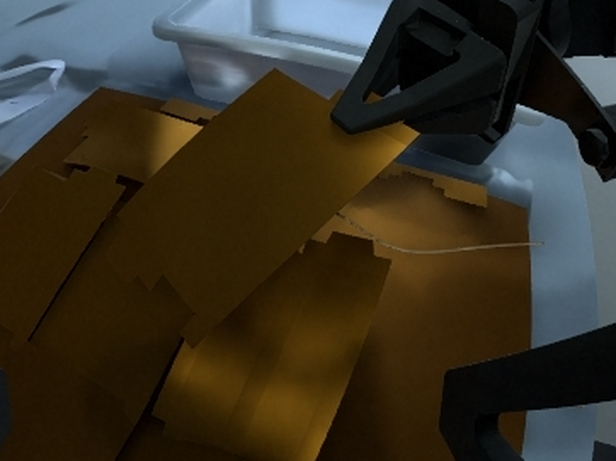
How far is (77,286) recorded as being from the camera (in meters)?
0.222

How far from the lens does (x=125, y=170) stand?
28.5 centimetres

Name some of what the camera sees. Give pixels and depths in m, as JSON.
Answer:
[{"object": "jagged orange-brown scrap", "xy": [444, 182], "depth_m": 0.333}, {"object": "white ribbon strip", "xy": [26, 101], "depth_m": 0.359}]

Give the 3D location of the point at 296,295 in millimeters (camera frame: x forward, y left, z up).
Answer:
(217, 5, -33)

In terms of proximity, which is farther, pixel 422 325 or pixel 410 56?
pixel 422 325

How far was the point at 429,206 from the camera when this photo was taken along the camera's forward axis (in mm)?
319

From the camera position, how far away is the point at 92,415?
7.18 inches

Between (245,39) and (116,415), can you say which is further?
(245,39)

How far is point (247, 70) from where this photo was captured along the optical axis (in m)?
0.340

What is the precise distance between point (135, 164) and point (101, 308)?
121 millimetres

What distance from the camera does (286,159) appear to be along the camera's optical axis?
18.1 cm

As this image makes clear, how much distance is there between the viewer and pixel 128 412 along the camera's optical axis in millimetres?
187

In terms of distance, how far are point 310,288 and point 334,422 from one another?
0.234 feet

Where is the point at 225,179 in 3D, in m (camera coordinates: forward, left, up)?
(0.182, 0.035, 0.022)

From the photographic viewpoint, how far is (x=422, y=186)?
13.10 inches

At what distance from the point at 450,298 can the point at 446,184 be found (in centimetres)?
10.3

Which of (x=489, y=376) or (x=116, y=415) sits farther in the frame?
(x=116, y=415)
